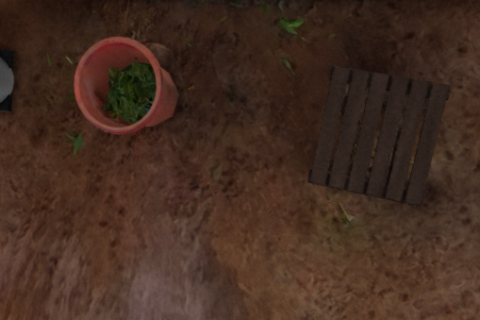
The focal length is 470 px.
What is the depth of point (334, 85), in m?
0.989
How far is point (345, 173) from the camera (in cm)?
99.9
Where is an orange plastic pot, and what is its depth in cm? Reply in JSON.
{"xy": [87, 81], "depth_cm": 112.5}
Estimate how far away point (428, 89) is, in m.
0.962
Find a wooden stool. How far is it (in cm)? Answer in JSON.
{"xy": [368, 85], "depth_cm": 98.4}
